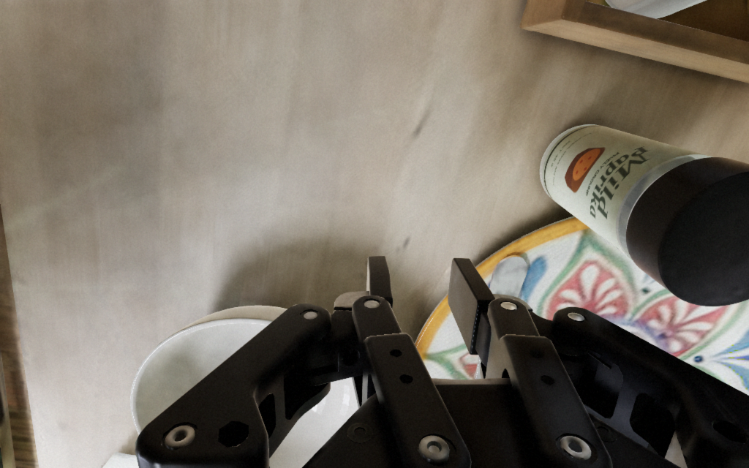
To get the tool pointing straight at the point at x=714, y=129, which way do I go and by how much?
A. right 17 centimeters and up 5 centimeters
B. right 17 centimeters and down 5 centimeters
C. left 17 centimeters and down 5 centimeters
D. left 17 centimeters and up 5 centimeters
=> A.
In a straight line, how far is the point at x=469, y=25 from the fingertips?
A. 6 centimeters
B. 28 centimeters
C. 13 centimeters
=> C.
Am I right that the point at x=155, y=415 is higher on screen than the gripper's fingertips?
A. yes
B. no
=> B.
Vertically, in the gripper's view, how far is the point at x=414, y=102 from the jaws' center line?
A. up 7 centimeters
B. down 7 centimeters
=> A.
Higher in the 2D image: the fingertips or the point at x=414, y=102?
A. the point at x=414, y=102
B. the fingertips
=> A.
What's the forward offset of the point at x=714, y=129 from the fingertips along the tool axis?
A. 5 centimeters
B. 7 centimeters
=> B.
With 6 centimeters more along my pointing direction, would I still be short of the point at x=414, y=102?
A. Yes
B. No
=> A.
